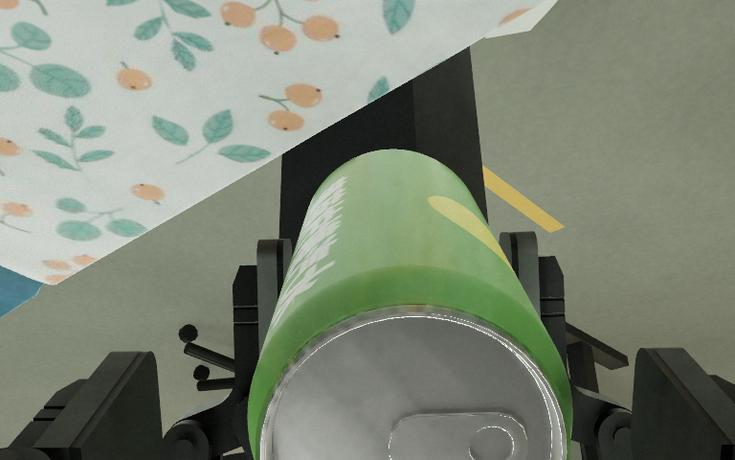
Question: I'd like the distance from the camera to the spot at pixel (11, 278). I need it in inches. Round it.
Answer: ~29in

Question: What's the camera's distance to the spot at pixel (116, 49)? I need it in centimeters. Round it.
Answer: ~48cm

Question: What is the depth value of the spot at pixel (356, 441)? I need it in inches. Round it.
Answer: ~5in

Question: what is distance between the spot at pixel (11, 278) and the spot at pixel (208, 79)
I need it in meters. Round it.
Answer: ~0.34m

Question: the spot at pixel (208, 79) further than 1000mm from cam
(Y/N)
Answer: N

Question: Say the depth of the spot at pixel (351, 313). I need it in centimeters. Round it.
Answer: ~13cm

